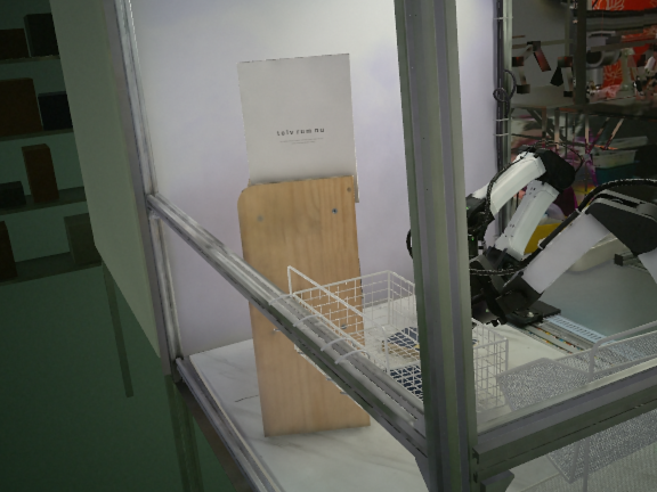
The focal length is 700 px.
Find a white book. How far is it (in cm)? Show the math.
Pixel: (305, 92)
Endpoints: (293, 58), (301, 178)
Apparent size = sqrt((301 - 293)^2 + (178 - 58)^2) = 120 px
Actual size: about 19.8 cm
Distance from the camera = focal length * actual size / apparent size = 700 * 19.8 / 120 = 115.5 cm
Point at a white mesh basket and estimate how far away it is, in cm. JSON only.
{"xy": [587, 464], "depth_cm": 66.9}
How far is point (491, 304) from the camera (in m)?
1.347
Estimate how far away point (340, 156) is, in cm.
118.3
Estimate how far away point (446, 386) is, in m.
0.524
